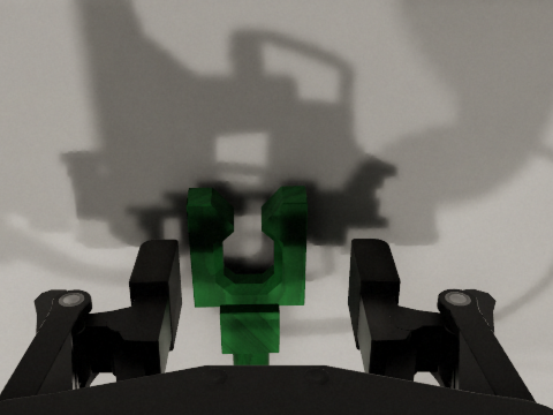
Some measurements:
In this photo, of the spot at pixel (324, 330) and the spot at pixel (120, 29), the one closer to the camera is the spot at pixel (120, 29).
In this photo, of the spot at pixel (186, 38) and the green forked peg located at (278, 287), the one closer to the camera is the spot at pixel (186, 38).
In this image, the depth of the spot at pixel (294, 235) is roughly 0.161 meters.
The range from the camera to the spot at pixel (279, 293) is 0.171 meters.
In this image, the depth of the spot at pixel (407, 164) is roughly 0.166 meters.
The camera is separated from the spot at pixel (241, 93) by 0.154 meters.
